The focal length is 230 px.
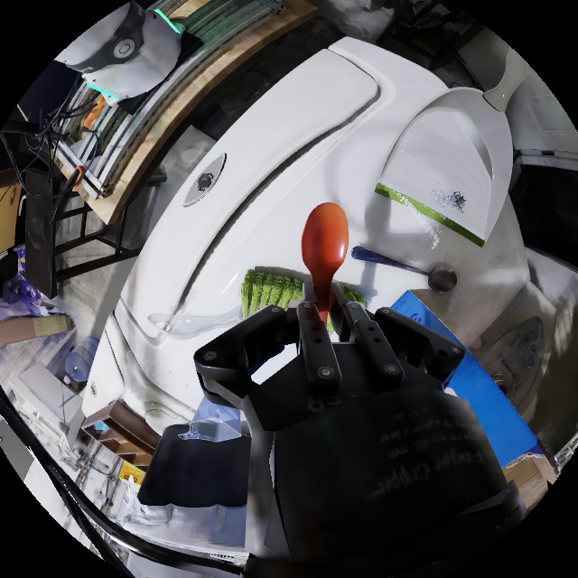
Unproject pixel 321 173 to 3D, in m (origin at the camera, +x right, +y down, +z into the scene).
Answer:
(0.035, -0.127, 0.226)

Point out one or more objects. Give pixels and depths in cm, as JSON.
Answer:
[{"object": "clear plastic dustpan", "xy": [423, 158], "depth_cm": 20.7}, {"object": "white appliance panel", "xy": [333, 99], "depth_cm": 20.3}, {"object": "orange spoon", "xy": [317, 251], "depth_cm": 15.9}, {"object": "green brush", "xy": [177, 324], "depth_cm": 29.3}, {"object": "black stool", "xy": [39, 237], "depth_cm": 43.5}]

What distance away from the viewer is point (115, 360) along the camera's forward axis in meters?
0.378

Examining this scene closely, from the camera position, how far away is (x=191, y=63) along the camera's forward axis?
206 mm

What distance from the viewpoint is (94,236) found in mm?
934

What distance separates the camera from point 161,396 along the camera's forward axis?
366 mm

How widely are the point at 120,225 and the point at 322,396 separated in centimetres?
114.3

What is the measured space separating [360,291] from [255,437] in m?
0.245

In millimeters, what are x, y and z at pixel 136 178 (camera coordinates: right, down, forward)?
(-295, -214, 333)

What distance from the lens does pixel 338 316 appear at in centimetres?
13.9

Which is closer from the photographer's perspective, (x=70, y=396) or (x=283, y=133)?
(x=283, y=133)

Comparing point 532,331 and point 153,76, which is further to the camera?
point 532,331

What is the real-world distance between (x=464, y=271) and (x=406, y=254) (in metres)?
0.117

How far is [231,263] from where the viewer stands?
270 mm

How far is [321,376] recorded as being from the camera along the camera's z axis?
73 millimetres

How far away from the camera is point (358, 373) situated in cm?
8.3

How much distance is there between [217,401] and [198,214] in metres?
0.253

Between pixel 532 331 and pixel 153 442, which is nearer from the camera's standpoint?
pixel 532 331
